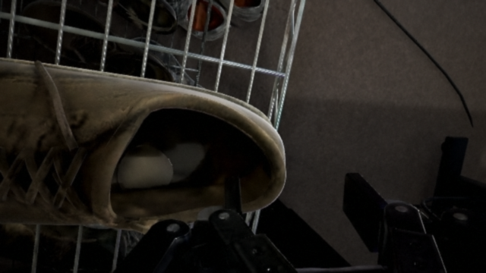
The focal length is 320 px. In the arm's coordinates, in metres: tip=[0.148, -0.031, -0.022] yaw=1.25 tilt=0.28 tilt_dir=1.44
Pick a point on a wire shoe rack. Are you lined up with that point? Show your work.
Wire shoe rack: pixel (95, 35)
Going straight down, the gripper lands at: (272, 179)
Gap right in the image ≈ -0.099 m
Gap up in the image ≈ 0.091 m
Image right, in the arm's axes = (cos(yaw), sin(yaw)) = (cos(1.25), sin(1.25)) = (0.315, 0.949)
Image up, in the arm's axes = (-sin(yaw), cos(yaw)) = (-0.949, 0.315)
Move = gap right × image right + gap up × image up = -0.099 × (0.315, 0.949) + 0.091 × (-0.949, 0.315) = (-0.118, -0.065) m
Target = tip + move = (0.148, -0.031) + (-0.118, -0.065) = (0.030, -0.096) m
Distance to move = √((-0.118)² + (-0.065)²) = 0.135 m
Lined up (within 0.02 m)? 0.135 ≥ 0.02, so no
